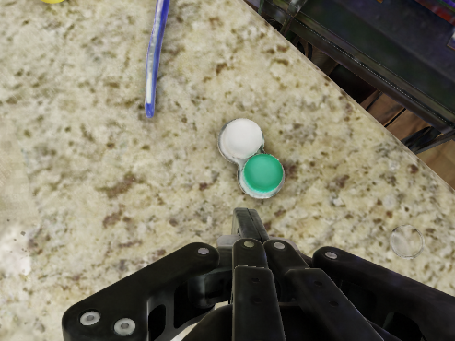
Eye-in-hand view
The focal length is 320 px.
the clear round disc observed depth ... 25.2 centimeters
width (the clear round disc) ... 2.8 centimeters
